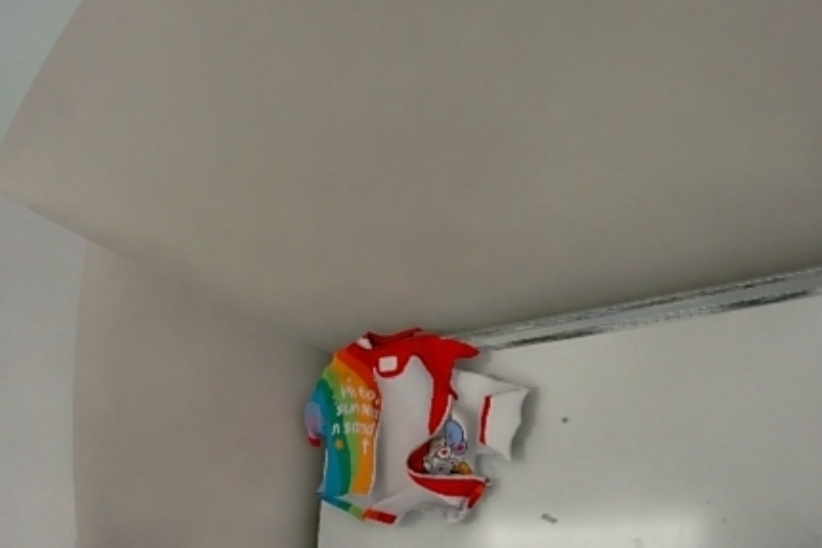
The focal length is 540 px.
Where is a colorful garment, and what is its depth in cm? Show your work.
Location: (380, 430)
Edges: (379, 521), (440, 337)
Size in the image = √((440 − 379)² + (521 − 337)²) = 194 px
Real size ≈ 38.5 cm
Distance from the camera = focal length × real size ÷ size in the image = 540 × 38.5 ÷ 194 = 107.2 cm
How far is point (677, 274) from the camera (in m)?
0.861
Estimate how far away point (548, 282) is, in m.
0.917
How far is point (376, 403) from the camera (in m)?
1.124
